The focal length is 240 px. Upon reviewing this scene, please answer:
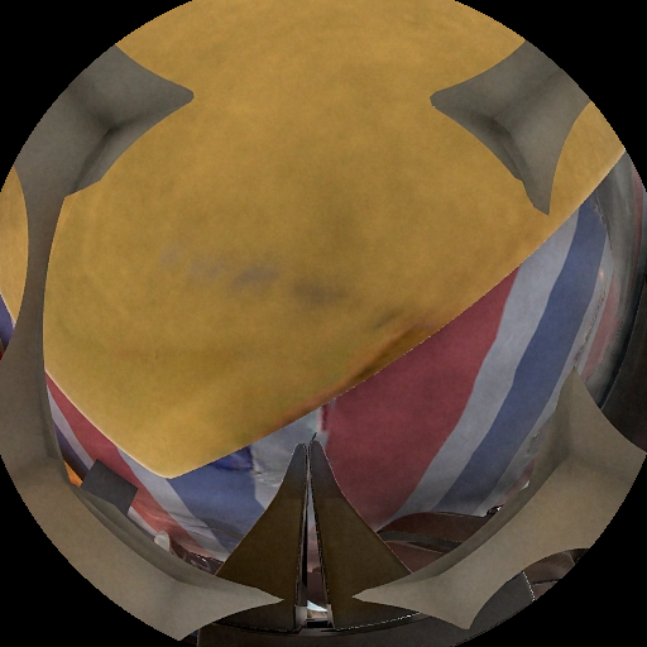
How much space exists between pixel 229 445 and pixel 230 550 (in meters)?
0.325

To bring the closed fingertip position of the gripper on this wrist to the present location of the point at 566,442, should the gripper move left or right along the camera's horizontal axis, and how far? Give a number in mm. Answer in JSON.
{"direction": "right", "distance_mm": 23}

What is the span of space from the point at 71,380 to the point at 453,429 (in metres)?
0.204

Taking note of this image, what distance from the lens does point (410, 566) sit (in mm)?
72

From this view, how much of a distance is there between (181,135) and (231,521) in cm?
26.8

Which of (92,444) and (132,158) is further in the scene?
(92,444)

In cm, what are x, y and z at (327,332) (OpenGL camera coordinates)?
(0.1, -0.2, -6.1)

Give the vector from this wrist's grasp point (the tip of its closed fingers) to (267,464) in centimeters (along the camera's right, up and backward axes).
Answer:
(-2.6, -2.8, -2.7)

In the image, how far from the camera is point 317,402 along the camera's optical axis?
2.77 inches

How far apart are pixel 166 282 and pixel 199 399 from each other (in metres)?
0.039

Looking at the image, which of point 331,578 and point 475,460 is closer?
point 331,578

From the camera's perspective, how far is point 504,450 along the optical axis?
139mm

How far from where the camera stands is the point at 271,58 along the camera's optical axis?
0.107ft

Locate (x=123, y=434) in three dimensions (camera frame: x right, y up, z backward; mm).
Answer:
(-95, -52, -77)

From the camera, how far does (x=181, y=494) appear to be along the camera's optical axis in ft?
0.469

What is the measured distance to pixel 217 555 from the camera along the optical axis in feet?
0.789

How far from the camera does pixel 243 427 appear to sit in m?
0.074

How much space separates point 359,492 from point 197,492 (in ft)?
0.411

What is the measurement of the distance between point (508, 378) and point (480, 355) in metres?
0.035

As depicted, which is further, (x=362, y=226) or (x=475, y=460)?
(x=475, y=460)

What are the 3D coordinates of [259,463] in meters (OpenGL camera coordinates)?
(-0.037, -0.082, -0.121)

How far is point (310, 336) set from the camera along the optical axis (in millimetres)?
62

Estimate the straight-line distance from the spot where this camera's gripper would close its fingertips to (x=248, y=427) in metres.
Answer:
0.034

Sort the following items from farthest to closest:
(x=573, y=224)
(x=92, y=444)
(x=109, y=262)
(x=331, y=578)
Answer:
(x=92, y=444)
(x=573, y=224)
(x=109, y=262)
(x=331, y=578)

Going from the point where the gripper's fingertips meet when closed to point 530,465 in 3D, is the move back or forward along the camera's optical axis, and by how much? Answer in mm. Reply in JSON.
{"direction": "forward", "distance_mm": 72}

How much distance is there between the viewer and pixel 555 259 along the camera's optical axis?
0.263 ft

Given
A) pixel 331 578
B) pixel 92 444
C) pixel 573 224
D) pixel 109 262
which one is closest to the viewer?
pixel 331 578
